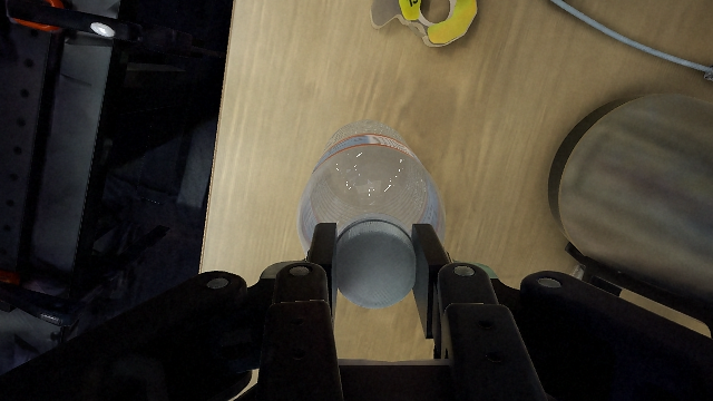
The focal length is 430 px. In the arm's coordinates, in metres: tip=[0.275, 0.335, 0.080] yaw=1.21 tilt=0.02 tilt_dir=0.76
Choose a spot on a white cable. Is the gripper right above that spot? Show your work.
White cable: at (707, 69)
Spot straight below the gripper: (365, 189)
Gap right in the image ≈ 0.268 m
Gap up in the image ≈ 0.060 m
Image right, in the arm's axes = (cos(yaw), sin(yaw)) = (cos(1.21), sin(1.21)) = (0.353, 0.936)
Image up, in the arm's axes = (-sin(yaw), cos(yaw)) = (-0.936, 0.353)
Move = gap right * image right + gap up * image up = 0.268 * (0.353, 0.936) + 0.060 * (-0.936, 0.353) = (0.038, 0.272) m
New position = tip + move = (0.275, 0.335) + (0.038, 0.272) = (0.313, 0.607) m
Distance to move = sqrt(0.038^2 + 0.272^2) = 0.275 m
Lined up (within 0.02 m)? 0.275 >= 0.02, so no
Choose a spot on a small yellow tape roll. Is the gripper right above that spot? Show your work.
Small yellow tape roll: at (380, 16)
Spot straight below the gripper: (365, 189)
Gap right in the image ≈ 0.014 m
Gap up in the image ≈ 0.097 m
Image right, in the arm's axes = (cos(yaw), sin(yaw)) = (cos(1.21), sin(1.21)) = (0.353, 0.936)
Image up, in the arm's axes = (-sin(yaw), cos(yaw)) = (-0.936, 0.353)
Move = gap right * image right + gap up * image up = 0.014 * (0.353, 0.936) + 0.097 * (-0.936, 0.353) = (-0.086, 0.047) m
New position = tip + move = (0.275, 0.335) + (-0.086, 0.047) = (0.189, 0.382) m
Distance to move = sqrt((-0.086)^2 + 0.047^2) = 0.098 m
Lined up (within 0.02 m)? 0.098 >= 0.02, so no
